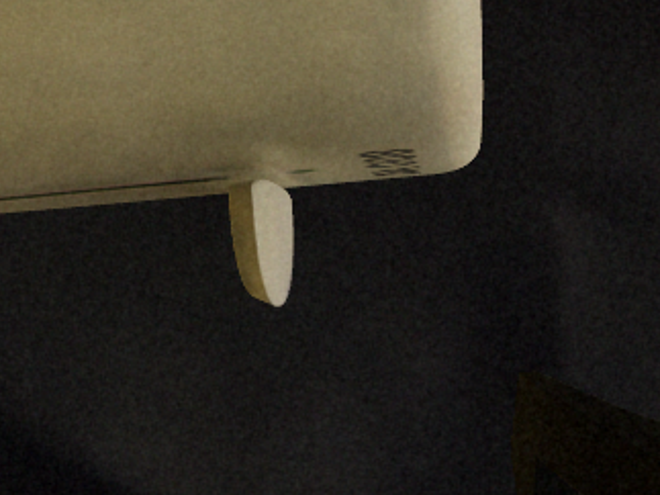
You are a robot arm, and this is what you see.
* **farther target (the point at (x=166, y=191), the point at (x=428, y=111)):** the point at (x=166, y=191)
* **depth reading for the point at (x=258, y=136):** 7.6 inches
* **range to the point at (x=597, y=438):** 6.0 inches
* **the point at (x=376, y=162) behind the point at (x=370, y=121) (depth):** 1.3 inches
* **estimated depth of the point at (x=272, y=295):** 8.7 inches
